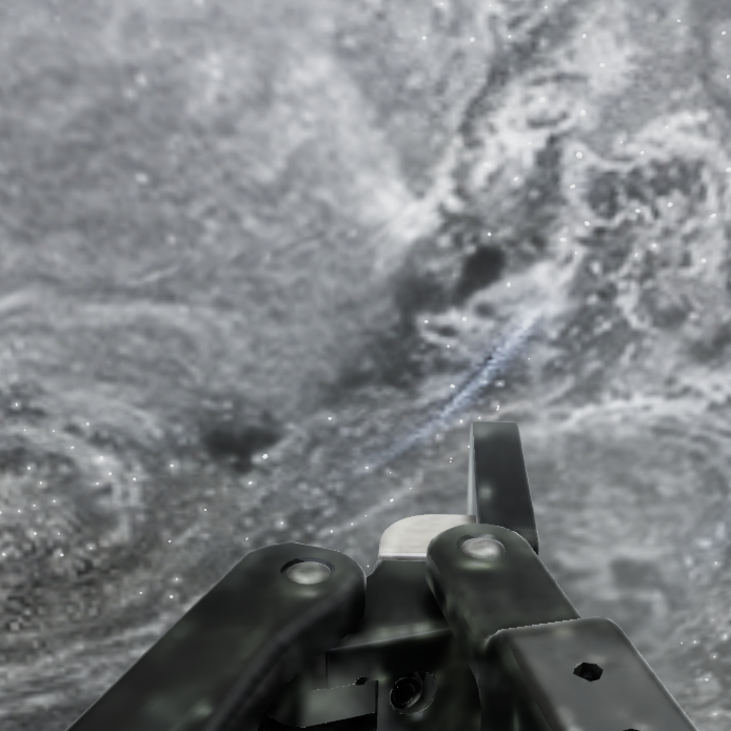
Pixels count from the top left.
pixel (225, 215) from gripper fingertips: 0.14 m.
gripper lateral delta to pixel (206, 397): Left by 0.10 m.
remaining stroke from the gripper tips to pixel (206, 397): 0.11 m.
